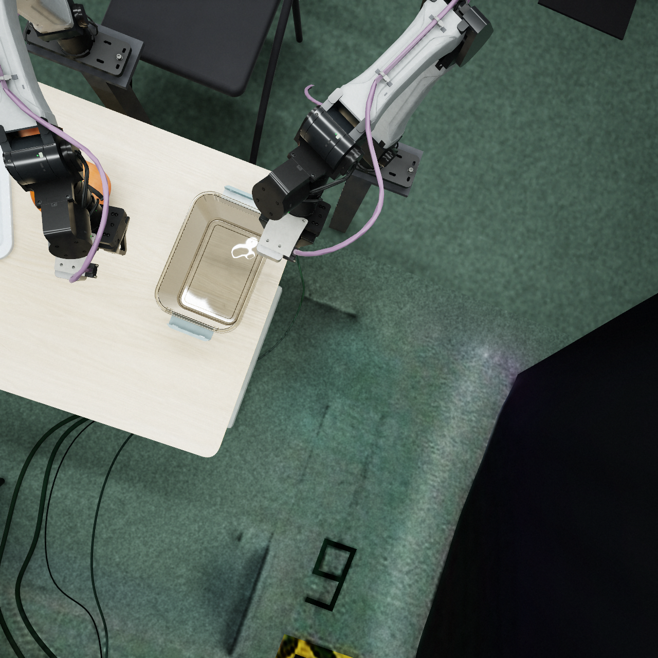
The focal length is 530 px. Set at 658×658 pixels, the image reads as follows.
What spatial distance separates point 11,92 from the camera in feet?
2.159

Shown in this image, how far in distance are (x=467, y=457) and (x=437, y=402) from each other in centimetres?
20.2

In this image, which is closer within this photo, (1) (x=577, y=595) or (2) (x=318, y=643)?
(1) (x=577, y=595)

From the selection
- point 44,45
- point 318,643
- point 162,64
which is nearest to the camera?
point 44,45

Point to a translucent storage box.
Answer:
[222, 247]

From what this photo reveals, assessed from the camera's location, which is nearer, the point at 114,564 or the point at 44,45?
the point at 44,45

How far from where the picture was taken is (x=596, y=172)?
5.912ft

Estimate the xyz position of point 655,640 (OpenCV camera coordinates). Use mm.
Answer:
(534, 510, 872)

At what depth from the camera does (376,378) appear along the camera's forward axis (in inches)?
67.14

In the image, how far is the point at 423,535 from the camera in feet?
5.575

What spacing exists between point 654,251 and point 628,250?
92 mm

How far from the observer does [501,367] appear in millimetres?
1745

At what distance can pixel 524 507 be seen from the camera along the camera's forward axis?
1.373m

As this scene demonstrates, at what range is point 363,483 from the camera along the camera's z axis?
1688 mm

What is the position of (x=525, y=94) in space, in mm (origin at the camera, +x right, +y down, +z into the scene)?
(660, -787, 1790)

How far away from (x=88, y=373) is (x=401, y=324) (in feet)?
3.203

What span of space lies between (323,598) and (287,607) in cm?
11.3

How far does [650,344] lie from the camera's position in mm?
1355
